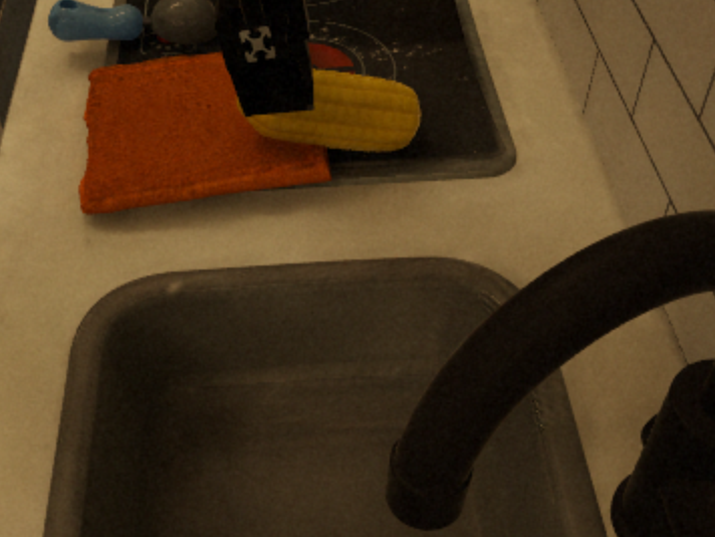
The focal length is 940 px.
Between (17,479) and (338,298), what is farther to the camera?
(338,298)

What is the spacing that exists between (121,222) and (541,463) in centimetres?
19.9

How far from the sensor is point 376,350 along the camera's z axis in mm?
410

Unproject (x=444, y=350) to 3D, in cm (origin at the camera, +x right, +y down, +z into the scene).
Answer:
(3.7, 3.5, 40.7)

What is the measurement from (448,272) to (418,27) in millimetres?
175

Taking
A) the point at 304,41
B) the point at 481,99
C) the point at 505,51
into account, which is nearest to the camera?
the point at 304,41

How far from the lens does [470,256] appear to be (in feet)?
1.27

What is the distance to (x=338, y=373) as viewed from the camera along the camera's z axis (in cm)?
41.7

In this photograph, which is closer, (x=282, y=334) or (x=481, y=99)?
(x=282, y=334)

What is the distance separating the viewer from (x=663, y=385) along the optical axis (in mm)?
344

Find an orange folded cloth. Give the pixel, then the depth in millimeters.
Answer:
(157, 113), 426 millimeters

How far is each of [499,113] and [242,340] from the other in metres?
0.16

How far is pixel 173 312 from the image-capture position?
37.3cm

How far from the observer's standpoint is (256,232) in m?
0.40

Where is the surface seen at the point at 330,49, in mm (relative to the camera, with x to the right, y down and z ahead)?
(-14, -111, 480)

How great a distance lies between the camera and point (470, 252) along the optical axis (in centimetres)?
38.8

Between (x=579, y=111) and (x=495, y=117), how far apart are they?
0.04 metres

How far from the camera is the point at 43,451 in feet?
1.05
